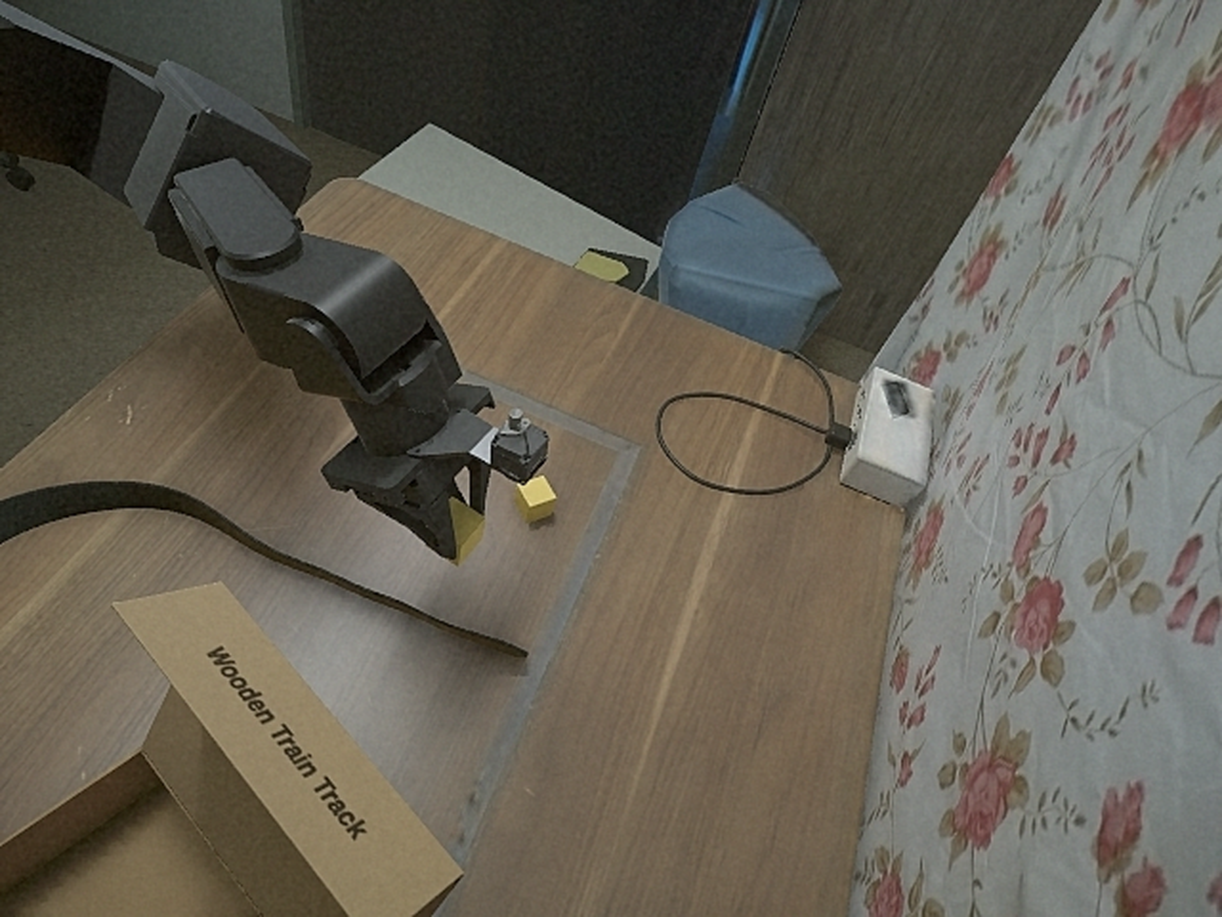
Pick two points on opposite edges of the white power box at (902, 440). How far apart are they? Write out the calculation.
True size ≈ 7.6 cm
Endpoints: (853, 430), (931, 446)
Size in the image = √((931 − 853)² + (446 − 430)²) = 80 px
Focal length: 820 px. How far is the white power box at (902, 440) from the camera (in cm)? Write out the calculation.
Depth = focal length × true size / size in the image = 820 × 7.6 / 80 = 77.9 cm
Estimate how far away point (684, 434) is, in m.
0.823
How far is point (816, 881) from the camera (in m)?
0.587
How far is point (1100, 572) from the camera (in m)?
0.442
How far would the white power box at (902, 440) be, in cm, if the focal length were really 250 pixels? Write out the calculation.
Depth = focal length × true size / size in the image = 250 × 7.6 / 80 = 23.8 cm
